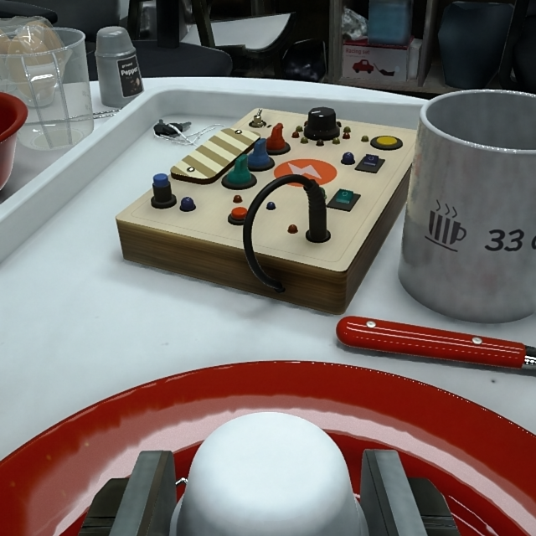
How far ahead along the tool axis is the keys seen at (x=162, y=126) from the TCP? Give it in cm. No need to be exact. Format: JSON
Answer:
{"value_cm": 43}
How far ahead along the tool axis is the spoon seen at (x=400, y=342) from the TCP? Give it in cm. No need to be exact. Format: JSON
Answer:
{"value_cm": 16}
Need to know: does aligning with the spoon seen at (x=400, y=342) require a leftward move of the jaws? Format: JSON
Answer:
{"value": false}
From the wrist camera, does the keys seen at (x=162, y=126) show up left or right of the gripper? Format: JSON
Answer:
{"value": "left"}
